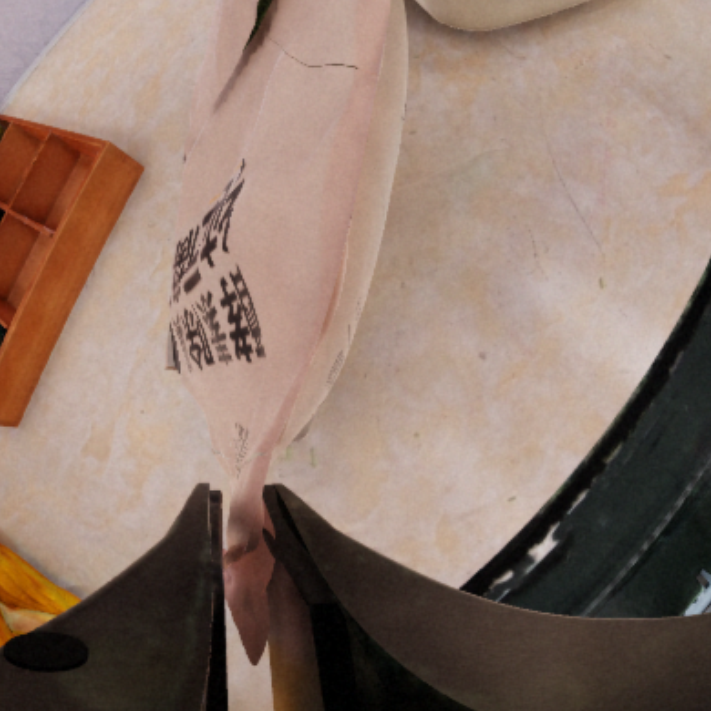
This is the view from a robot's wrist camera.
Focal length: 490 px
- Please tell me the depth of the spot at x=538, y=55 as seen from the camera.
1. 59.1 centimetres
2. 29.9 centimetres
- 2
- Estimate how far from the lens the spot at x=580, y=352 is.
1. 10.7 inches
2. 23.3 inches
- 1
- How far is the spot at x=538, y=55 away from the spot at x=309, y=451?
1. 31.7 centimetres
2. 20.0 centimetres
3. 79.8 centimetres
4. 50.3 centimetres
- 1
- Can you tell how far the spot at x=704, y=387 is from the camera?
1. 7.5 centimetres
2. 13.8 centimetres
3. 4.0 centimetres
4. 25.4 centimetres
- 4
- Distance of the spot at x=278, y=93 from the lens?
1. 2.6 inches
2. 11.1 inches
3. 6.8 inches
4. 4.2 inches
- 4
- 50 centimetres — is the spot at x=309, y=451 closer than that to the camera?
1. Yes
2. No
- 1
